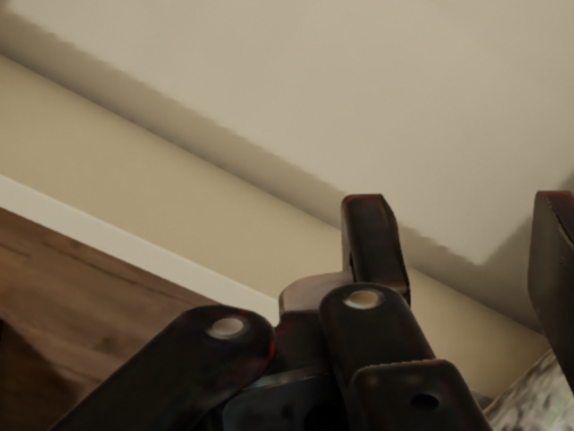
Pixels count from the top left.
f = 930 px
Q: the depth at the surface at 239,104 in cm? Round it.
A: 39
Q: Can you tell how far the surface at 297,55 is from the camera in cm? Round it.
A: 38
Q: In this image, which is closer: the surface at 388,410 or the surface at 55,234?
A: surface at 388,410
Q: Where along the depth axis is the surface at 512,50, counting from the camera in cm? Round it.
A: 39
Q: How far does the camera sit from the surface at 100,189 in cm? Round it.
A: 34
Q: Along the viewing direction, how far away is the surface at 311,244 in cm? Round it.
A: 41
